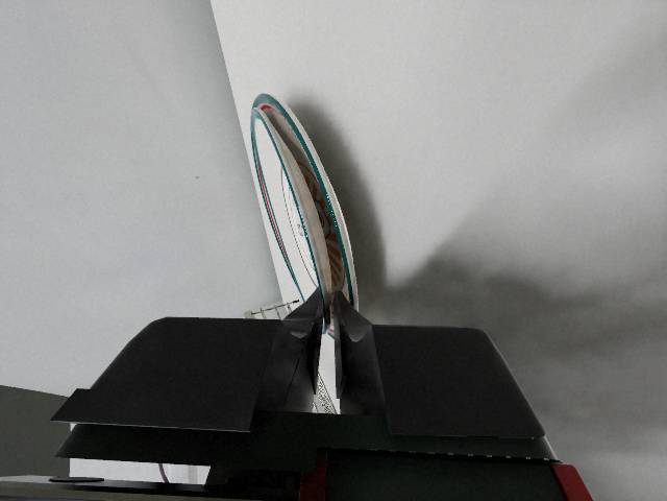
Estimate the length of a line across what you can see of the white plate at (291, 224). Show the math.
Actual size ≈ 12.6 cm
Opposite edges: (263, 111), (330, 326)
Apparent size = √((330 - 263)² + (326 - 111)²) = 225 px
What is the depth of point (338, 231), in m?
0.095
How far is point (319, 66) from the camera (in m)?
0.105
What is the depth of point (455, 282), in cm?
7.7
